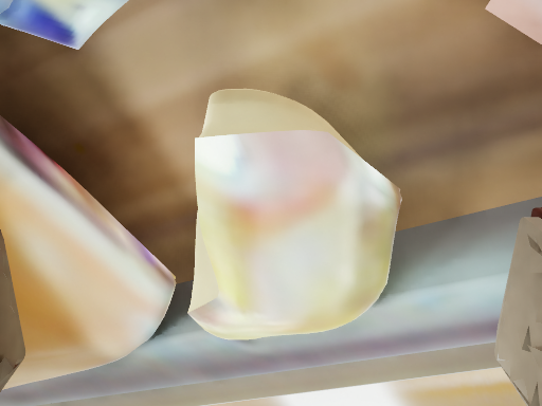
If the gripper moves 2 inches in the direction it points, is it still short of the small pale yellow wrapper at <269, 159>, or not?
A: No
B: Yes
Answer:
A
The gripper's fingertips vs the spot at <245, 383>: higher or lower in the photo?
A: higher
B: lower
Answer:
A
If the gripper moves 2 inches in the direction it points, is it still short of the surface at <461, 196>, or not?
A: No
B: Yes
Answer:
B
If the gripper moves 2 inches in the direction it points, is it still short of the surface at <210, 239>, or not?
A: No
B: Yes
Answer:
A
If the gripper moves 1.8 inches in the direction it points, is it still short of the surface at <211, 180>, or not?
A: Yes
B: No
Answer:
B
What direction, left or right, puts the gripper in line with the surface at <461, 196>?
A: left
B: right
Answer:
B
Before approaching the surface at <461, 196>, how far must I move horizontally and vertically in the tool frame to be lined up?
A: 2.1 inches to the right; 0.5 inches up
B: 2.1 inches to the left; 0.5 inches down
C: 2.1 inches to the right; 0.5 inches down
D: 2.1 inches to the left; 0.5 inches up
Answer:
C
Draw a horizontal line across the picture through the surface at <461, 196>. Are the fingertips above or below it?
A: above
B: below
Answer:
B
